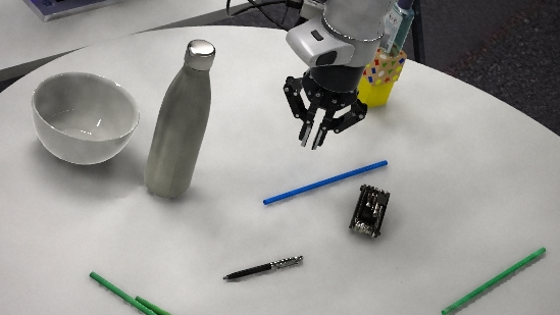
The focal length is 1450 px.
From this vantage point, how far off is the metal bottle at (181,148), in m? Reply in plain English.

From the look of it, the metal bottle at (181,148) is 2.02 m from the camera.

How far do you reckon the metal bottle at (181,148) is from the bowl at (98,121), in m? Reply in plain English.

The metal bottle at (181,148) and the bowl at (98,121) sit about 0.19 m from each other.

The spot at pixel (151,210) is how far from the camera, in m? Reply in plain English.

The depth of the spot at pixel (151,210) is 2.06 m.

What's the distance from my viewpoint to the green straw at (492,281), in m? Reply in plain English.

The green straw at (492,281) lies at roughly 2.12 m from the camera.

I want to know how far the bowl at (98,121) is from the camera. Use m. Reply in plain English.

The bowl at (98,121) has a depth from the camera of 2.14 m.

